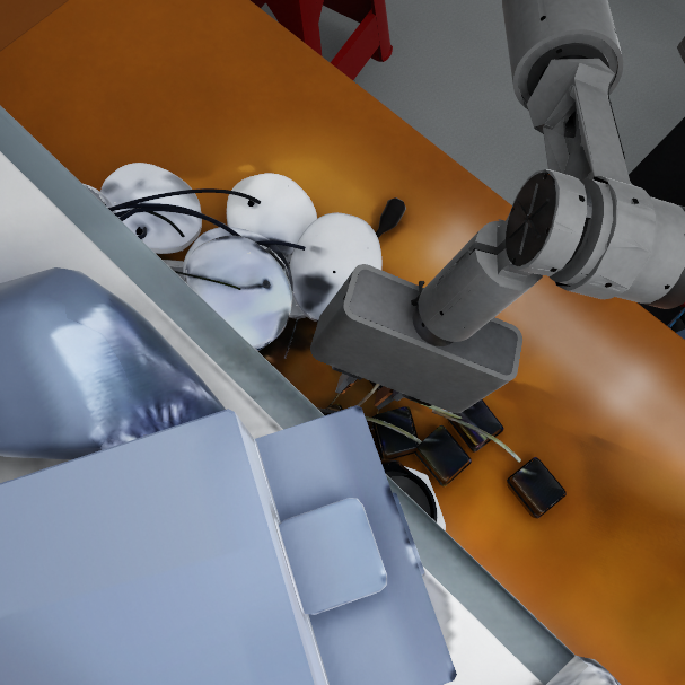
The distance between the lens and point 558,612 is 0.82 meters.
For point 33,682 versus point 347,567, the deeper object is point 347,567.
The distance separating point 347,567 and point 391,605 is roughly 0.03 meters.
From the viewpoint of this photo, point 486,668 is 0.40 meters away.
Relative to the camera, point 391,605 sits at a depth of 0.34 meters.
Point 568,547 lies at a distance from point 442,585 of about 0.46 meters.
A string stretched from point 486,668 to point 558,612 would measure 0.46 meters.
